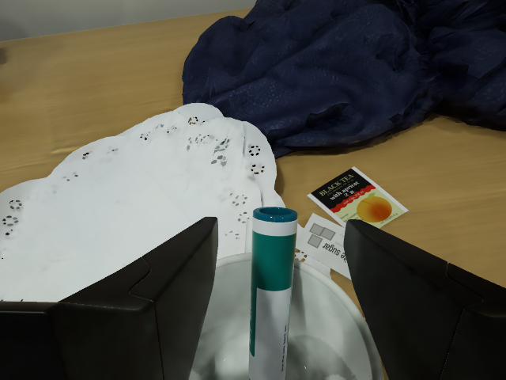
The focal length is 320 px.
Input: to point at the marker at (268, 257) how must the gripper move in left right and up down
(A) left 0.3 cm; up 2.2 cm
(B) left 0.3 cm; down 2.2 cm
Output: B
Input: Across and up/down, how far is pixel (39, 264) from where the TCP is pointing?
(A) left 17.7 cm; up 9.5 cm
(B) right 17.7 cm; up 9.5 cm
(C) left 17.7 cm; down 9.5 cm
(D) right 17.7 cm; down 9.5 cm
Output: C
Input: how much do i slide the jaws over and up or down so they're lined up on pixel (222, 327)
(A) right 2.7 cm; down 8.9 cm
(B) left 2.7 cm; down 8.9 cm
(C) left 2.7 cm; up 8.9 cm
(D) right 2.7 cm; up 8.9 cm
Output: B
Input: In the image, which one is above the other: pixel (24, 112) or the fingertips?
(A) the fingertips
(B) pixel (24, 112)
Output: B
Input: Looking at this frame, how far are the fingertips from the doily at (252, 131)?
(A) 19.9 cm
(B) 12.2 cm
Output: A
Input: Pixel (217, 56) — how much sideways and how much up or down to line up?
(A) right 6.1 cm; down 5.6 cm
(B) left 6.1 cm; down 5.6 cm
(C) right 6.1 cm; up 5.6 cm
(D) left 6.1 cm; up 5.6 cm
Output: D
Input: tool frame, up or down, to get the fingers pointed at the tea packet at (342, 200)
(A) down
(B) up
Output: A
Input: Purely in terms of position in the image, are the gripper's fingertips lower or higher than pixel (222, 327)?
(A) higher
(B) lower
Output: A
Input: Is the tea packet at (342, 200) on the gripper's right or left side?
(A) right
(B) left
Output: A
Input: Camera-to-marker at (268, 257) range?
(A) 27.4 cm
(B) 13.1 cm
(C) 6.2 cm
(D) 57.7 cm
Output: B
